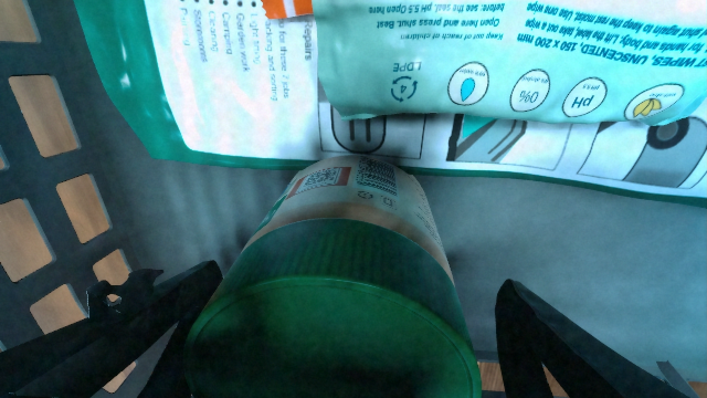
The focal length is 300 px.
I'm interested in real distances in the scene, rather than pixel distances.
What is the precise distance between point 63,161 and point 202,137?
48 millimetres

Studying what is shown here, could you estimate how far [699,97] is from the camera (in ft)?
0.307

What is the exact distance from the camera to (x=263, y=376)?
65 mm

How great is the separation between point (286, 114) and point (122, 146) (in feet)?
0.251

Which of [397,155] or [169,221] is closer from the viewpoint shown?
[397,155]

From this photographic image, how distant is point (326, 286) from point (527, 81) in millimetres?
75

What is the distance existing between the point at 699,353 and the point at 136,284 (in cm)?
23.9

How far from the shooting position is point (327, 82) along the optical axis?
0.093m

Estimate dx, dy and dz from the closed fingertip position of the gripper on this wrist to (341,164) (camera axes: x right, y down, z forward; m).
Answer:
(-0.005, -0.041, 0.003)

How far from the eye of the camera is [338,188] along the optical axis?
0.279ft

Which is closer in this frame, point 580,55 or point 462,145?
point 580,55

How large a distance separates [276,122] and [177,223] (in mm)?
83

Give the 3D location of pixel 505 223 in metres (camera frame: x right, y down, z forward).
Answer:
(0.069, 0.011, 0.137)

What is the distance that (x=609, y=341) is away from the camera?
15.3 cm

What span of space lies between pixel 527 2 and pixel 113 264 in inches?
10.03

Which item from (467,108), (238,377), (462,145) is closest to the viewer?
(238,377)

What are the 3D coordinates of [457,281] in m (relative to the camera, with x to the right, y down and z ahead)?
(0.053, 0.042, 0.153)

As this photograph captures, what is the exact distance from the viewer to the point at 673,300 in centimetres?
14.7

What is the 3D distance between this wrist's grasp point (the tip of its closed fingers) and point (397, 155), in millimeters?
49

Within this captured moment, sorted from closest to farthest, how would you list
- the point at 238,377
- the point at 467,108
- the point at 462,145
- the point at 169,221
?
the point at 238,377, the point at 467,108, the point at 462,145, the point at 169,221

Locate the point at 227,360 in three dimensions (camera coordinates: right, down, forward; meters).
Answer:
(-0.027, 0.034, 0.064)

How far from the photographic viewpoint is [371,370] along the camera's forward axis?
6.2 cm

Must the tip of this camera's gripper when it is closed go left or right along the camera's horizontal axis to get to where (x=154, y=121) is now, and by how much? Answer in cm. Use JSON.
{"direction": "left", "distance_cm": 7.4}

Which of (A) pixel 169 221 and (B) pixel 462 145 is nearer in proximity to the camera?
(B) pixel 462 145

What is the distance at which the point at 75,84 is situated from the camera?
0.360 feet

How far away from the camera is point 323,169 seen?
10.3 centimetres

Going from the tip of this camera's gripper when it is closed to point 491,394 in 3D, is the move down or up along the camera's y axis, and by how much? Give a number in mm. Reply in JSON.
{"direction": "down", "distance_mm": 56}
